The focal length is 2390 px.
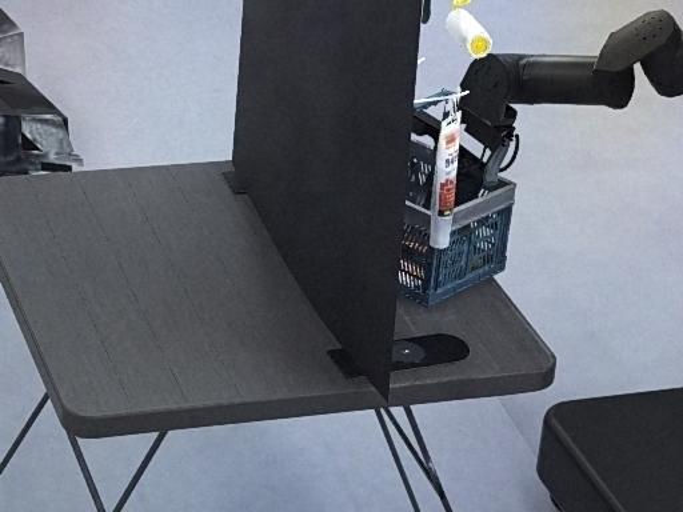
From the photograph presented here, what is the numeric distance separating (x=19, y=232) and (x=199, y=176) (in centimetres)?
37.0

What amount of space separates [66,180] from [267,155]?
1.203ft

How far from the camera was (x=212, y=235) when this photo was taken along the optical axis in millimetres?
3854

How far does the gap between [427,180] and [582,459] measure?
790 mm

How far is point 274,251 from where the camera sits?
150.52 inches

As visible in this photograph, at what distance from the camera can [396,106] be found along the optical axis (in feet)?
10.77

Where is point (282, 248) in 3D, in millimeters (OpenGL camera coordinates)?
(-94, 12, -3798)

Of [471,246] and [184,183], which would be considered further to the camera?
[184,183]

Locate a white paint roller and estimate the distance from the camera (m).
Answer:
[478,44], 3.340 m

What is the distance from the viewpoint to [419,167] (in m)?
3.89

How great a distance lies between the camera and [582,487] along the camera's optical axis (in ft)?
14.04

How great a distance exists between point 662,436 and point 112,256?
1.18 metres

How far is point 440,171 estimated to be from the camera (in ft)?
11.34

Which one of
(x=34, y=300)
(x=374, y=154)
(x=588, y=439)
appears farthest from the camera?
(x=588, y=439)

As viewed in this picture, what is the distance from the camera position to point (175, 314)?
11.873 ft

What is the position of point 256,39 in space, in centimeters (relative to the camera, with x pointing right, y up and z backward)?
(-13.7, 35.1, -387.1)

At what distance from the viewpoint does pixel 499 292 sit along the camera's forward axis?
12.353ft

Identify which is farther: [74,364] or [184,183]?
[184,183]
